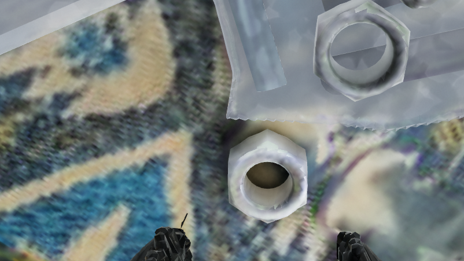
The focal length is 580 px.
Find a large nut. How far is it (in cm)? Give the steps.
Position in the image: (358, 83)
Edge pixels: (314, 44), (407, 53)
Size in pixels = sqrt((407 - 314)**2 + (53 - 44)**2) = 93 px
True size ~ 1.6 cm
Distance = focal length * true size / size in pixels = 580 * 1.6 / 93 = 10.0 cm
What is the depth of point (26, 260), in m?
0.128
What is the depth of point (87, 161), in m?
0.122
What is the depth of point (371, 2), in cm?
10.0
